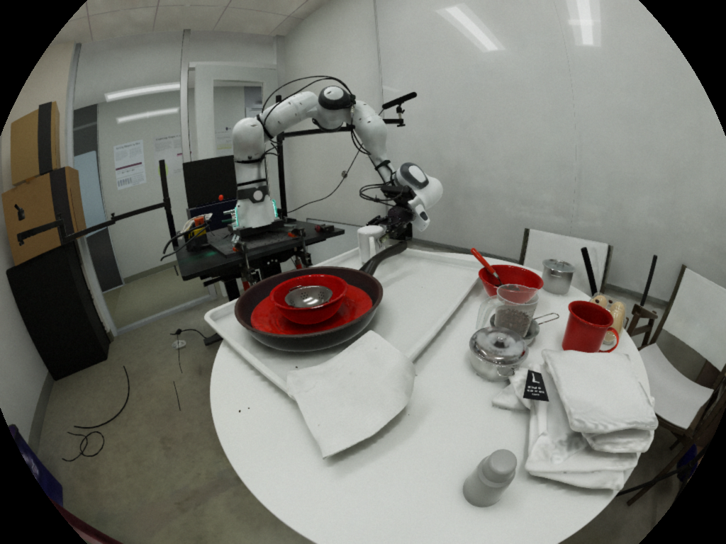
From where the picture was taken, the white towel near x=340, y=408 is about 29 centimeters away.
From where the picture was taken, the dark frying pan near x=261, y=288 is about 61 centimeters away.
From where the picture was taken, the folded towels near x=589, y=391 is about 21 centimeters away.
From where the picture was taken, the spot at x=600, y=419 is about 17 centimeters away.
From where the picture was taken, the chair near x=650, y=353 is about 59 centimeters away.
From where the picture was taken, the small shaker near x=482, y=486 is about 17 centimeters away.
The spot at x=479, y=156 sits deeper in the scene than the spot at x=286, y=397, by 88 centimeters.
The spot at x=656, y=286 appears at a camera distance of 70 centimeters.
